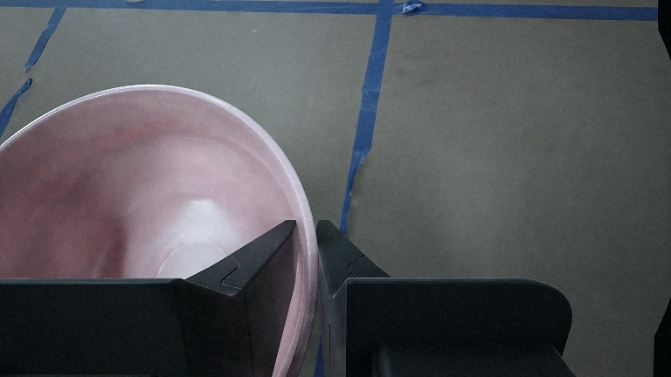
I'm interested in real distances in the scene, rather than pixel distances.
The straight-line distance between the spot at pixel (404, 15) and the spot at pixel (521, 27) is 2.7 inches.
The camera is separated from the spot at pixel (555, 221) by 6.7 inches.
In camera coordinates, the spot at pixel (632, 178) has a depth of 6.8 inches.
